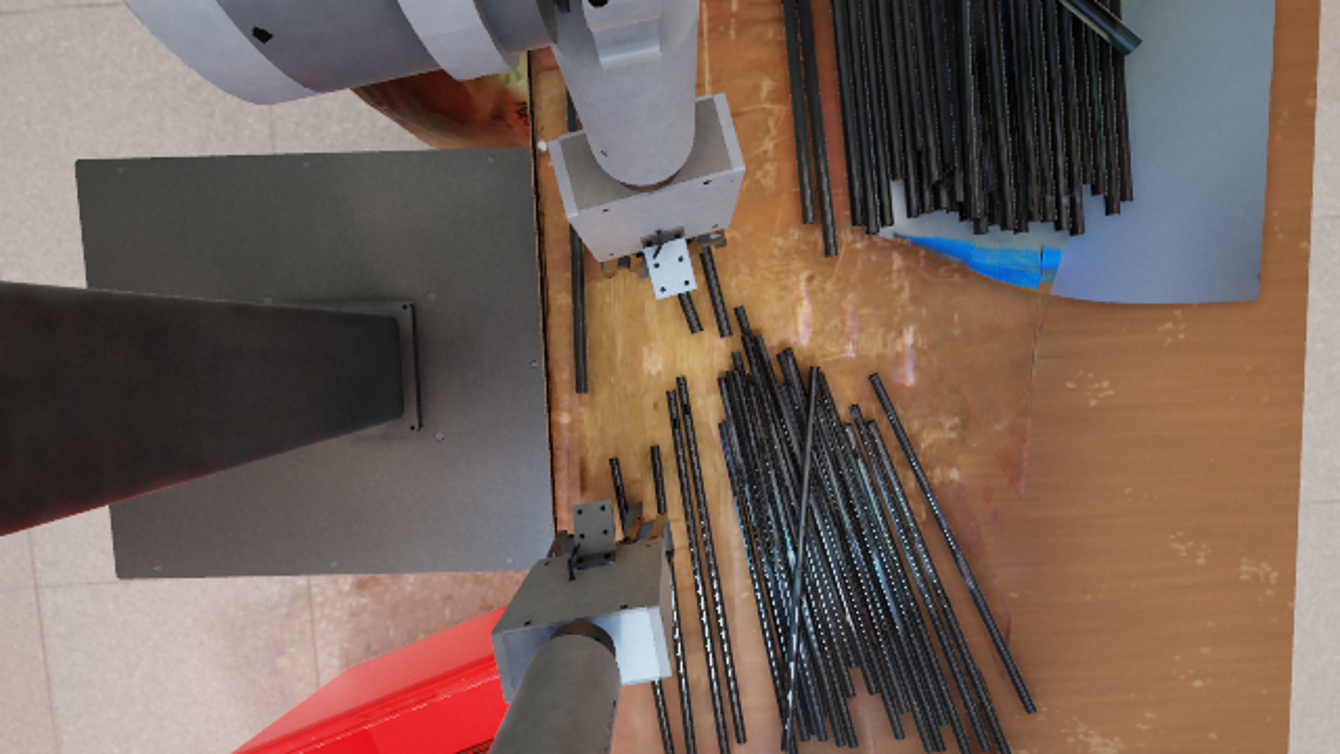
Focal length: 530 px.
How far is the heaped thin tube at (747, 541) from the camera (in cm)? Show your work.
Physical size ≈ 27.5 cm
Edges: (722, 422), (783, 705)
Apparent size = √((783 − 722)² + (705 − 422)²) = 289 px
Distance = focal length × physical size ÷ apparent size = 530 × 27.5 ÷ 289 = 50.4 cm
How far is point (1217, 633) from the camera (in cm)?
50.3
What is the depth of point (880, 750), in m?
0.512
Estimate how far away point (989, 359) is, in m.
0.485
